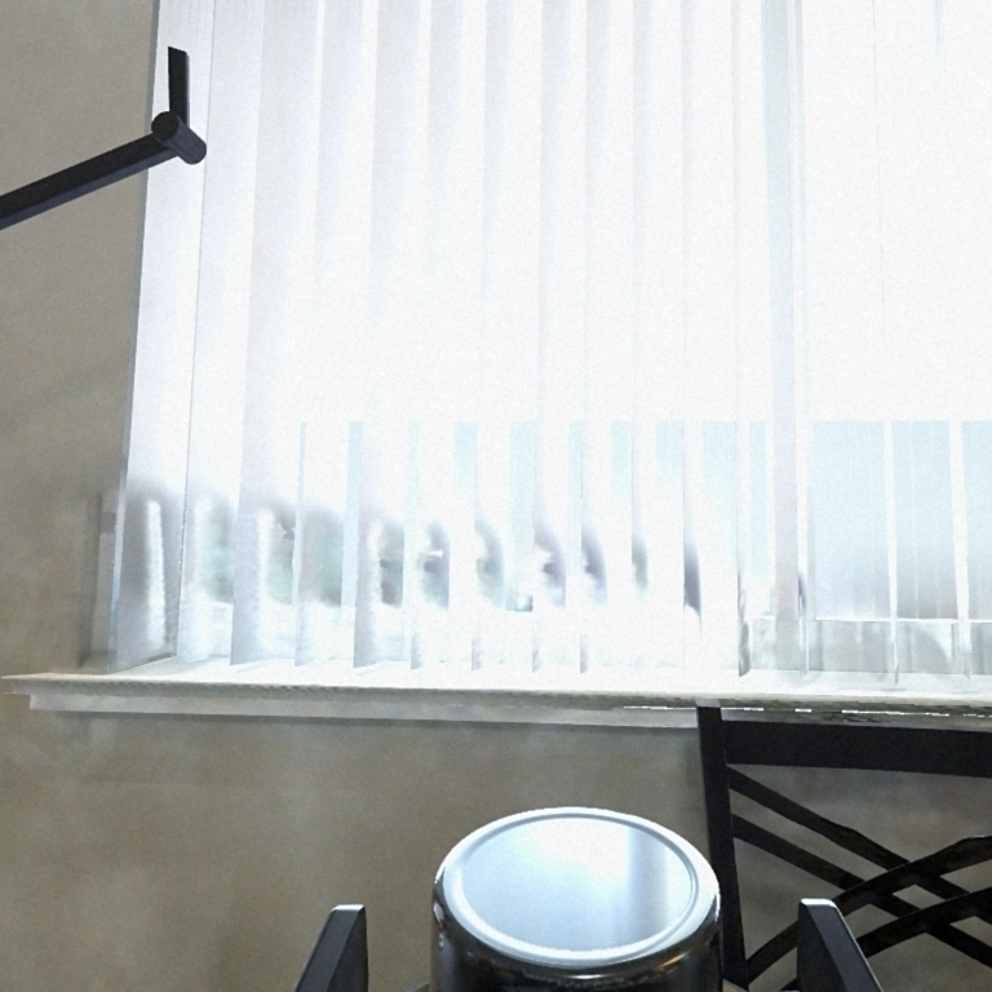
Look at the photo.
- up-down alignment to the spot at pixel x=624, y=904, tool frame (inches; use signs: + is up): -1.1
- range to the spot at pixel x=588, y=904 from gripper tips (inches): 1.6
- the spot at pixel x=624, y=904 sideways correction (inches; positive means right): 0.5
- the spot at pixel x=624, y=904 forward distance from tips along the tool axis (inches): 1.1
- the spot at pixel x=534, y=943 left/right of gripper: left
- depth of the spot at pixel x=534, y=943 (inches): 5.7
